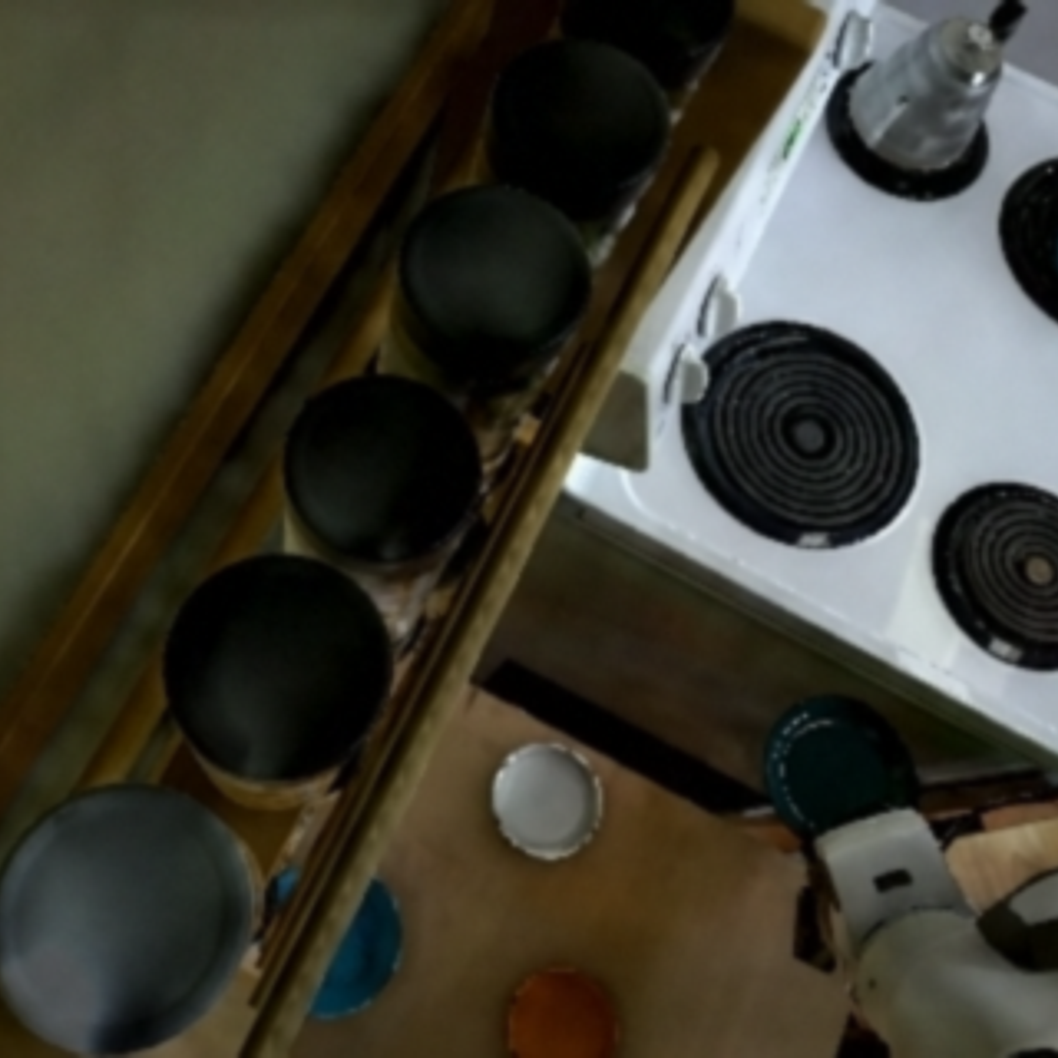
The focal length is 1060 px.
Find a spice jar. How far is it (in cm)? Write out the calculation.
Position in the image: (84, 943)
Opposite edges: (28, 826), (209, 1007)
Apparent size = √((209 − 28)² + (1007 − 826)²) = 256 px
True size ≈ 4.2 cm
Distance from the camera = focal length × true size / apparent size = 1060 × 4.2 / 256 = 17.4 cm
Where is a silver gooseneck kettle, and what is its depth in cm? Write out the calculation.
Position in the image: (924, 120)
Opposite edges: (873, 66), (972, 135)
Apparent size = √((972 − 873)² + (135 − 66)²) = 121 px
True size ≈ 12.8 cm
Distance from the camera = focal length × true size / apparent size = 1060 × 12.8 / 121 = 112.1 cm
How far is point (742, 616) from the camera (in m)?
1.069
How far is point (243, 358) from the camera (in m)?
0.253
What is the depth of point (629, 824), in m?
0.913
